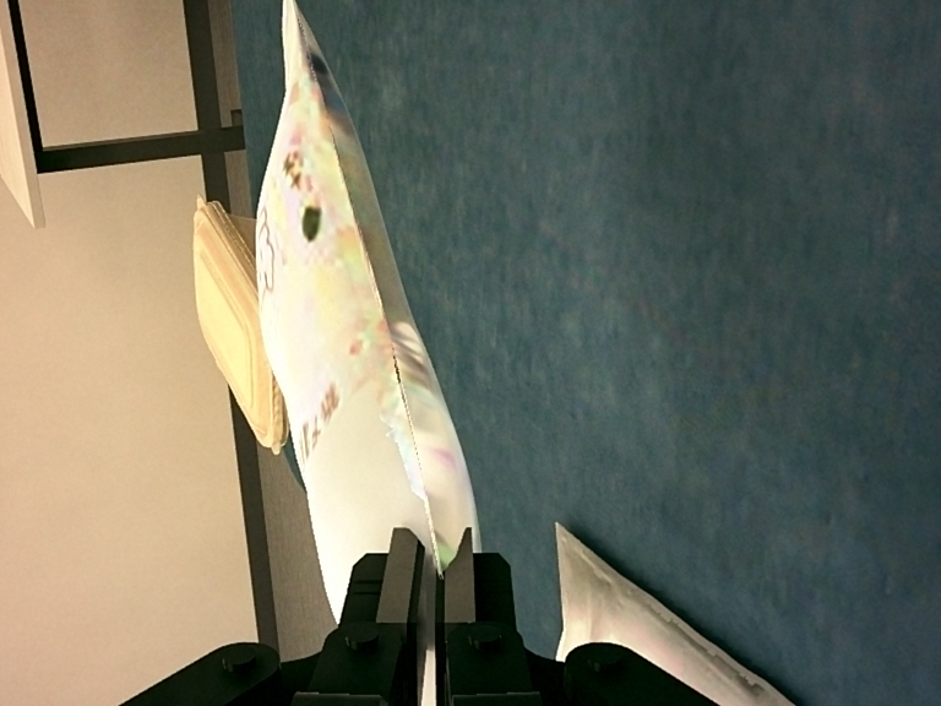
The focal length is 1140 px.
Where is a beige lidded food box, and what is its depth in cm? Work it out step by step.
Location: (249, 378)
Edge pixels: (207, 204), (258, 440)
Span in the image = √((258 − 207)² + (440 − 204)²) = 241 px
Actual span ≈ 18.4 cm
Depth = focal length × actual span / span in the image = 1140 × 18.4 / 241 = 87.0 cm
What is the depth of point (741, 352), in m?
0.415
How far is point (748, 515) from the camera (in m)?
0.431
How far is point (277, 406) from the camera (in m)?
0.797
